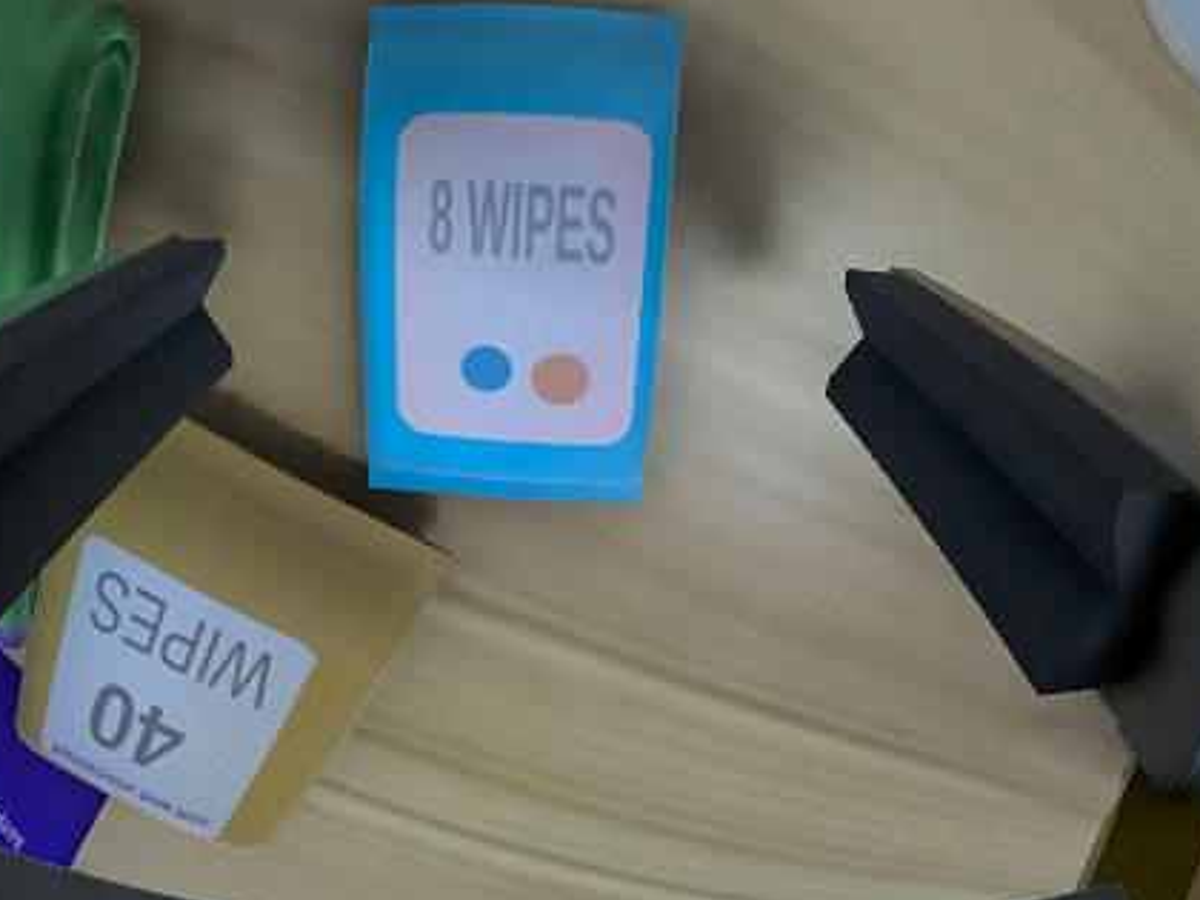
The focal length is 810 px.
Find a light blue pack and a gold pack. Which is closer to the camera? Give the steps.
Light blue pack: pixel (552, 178), depth ≈ 12.5 cm
Gold pack: pixel (210, 587), depth ≈ 14.9 cm
Comparison: 12.5 < 14.9
Answer: light blue pack
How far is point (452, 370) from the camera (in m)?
0.139
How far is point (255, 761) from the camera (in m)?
0.170
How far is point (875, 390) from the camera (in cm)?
10.2
